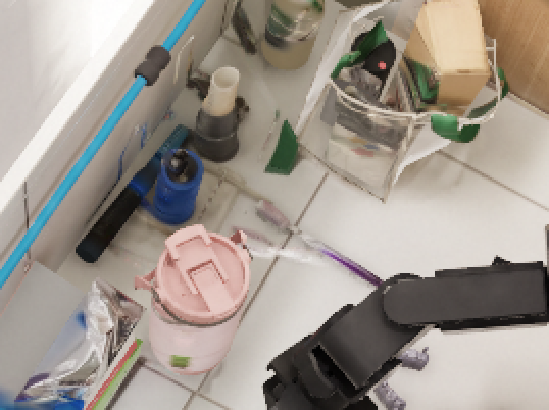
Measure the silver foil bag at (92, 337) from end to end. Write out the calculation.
True span ≈ 12.4 cm
Opposite edges: (49, 403), (122, 293)
Span in pixels = √((122 − 49)² + (403 − 293)²) = 132 px
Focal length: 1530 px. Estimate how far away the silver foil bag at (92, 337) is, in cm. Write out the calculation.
Depth = focal length × true span / span in pixels = 1530 × 12.4 / 132 = 143.7 cm
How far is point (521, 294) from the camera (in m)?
1.387
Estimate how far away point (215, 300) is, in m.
1.478
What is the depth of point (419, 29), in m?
1.633
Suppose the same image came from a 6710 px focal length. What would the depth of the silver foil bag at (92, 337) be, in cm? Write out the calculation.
Depth = focal length × true span / span in pixels = 6710 × 12.4 / 132 = 630.3 cm
